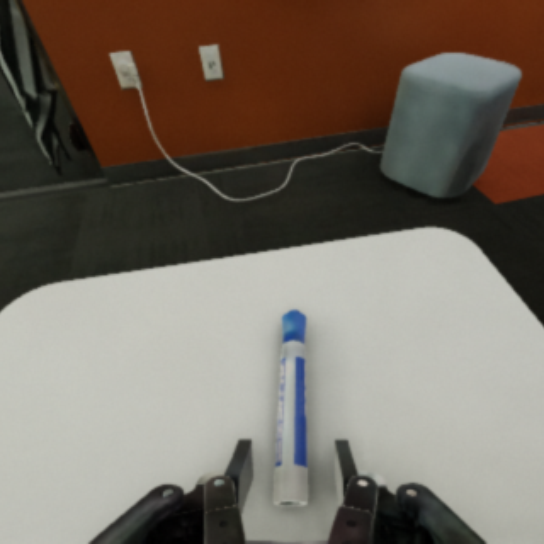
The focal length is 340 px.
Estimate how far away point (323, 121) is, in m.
1.61
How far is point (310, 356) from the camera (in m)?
0.24
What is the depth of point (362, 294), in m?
0.28
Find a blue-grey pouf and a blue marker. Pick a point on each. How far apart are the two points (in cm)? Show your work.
Blue-grey pouf: pixel (456, 104), depth ~ 116.6 cm
Blue marker: pixel (294, 422), depth ~ 19.3 cm
Gap across the image ~ 85.6 cm
Depth gap = 116.6 - 19.3 = 97.3 cm
Total distance = sqrt(gap across the image**2 + depth gap**2) = sqrt(85.6**2 + 97.3**2) = 129.6 cm
